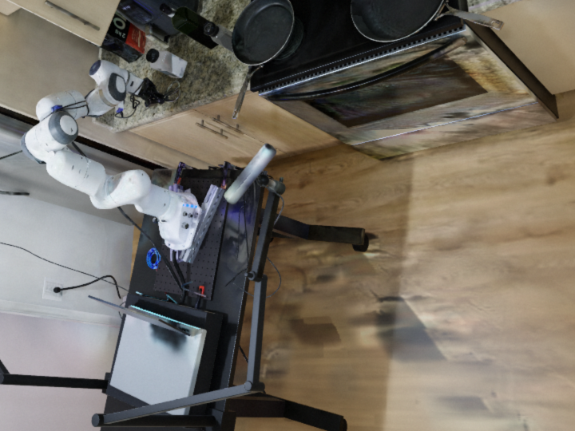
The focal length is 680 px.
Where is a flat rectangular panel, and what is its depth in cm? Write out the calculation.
Location: (144, 363)
Edge pixels: (129, 394), (148, 311)
Span in the image = sqrt((148 - 129)**2 + (394 - 311)**2) = 85 px
Real span ~ 29.9 cm
Depth = focal length * real span / span in the image = 680 * 29.9 / 85 = 239.2 cm
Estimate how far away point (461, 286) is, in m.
2.678
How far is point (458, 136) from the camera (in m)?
2.746
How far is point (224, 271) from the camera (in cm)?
247.0
